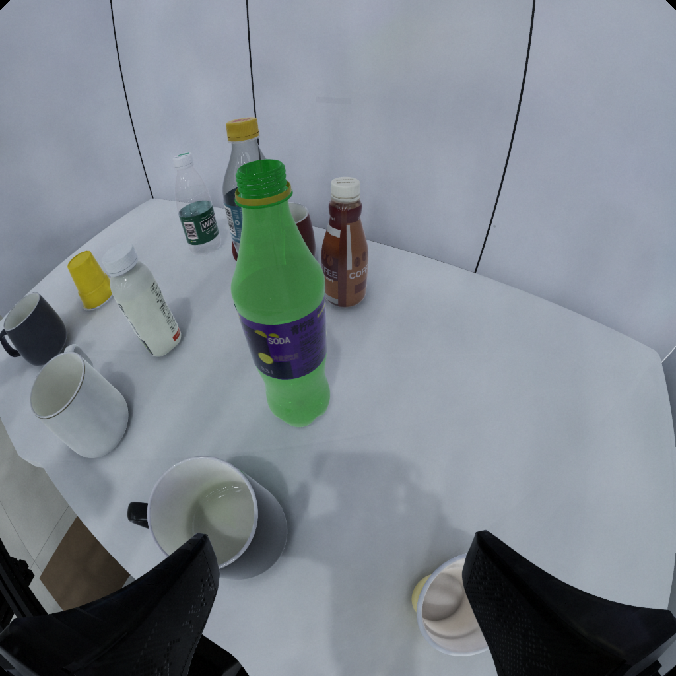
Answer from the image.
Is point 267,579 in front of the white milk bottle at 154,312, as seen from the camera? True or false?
true
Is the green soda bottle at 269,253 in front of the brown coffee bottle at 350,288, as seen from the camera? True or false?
true
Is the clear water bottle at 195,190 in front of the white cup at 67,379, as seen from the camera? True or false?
false
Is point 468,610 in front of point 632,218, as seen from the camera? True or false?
true
